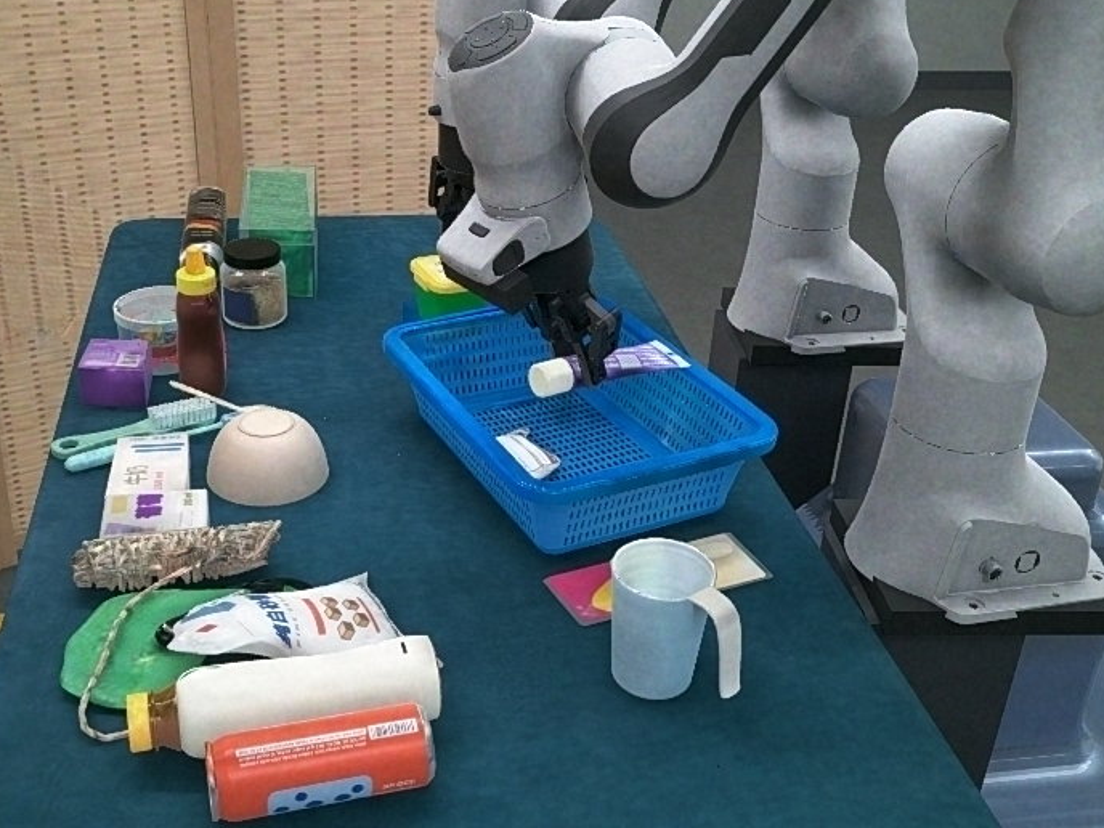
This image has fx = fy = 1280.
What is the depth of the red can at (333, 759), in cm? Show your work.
True size ≈ 15.0 cm
Edge pixels: (208, 781), (433, 742)
Apparent size = √((433 - 208)² + (781 - 742)²) = 228 px
Distance from the camera = focal length × true size / apparent size = 1280 × 15.0 / 228 = 84.2 cm
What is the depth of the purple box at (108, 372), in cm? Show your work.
True size ≈ 7.8 cm
Edge pixels: (78, 371), (152, 374)
Apparent size = √((152 - 78)² + (374 - 371)²) = 74 px
Distance from the camera = focal length × true size / apparent size = 1280 × 7.8 / 74 = 134.9 cm
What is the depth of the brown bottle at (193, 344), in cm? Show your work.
True size ≈ 5.0 cm
Edge pixels: (176, 346), (224, 342)
Apparent size = √((224 - 176)² + (346 - 342)²) = 48 px
Distance from the camera = focal length × true size / apparent size = 1280 × 5.0 / 48 = 133.3 cm
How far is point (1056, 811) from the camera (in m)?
1.38
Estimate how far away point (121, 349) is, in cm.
138.2
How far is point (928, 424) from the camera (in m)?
1.04
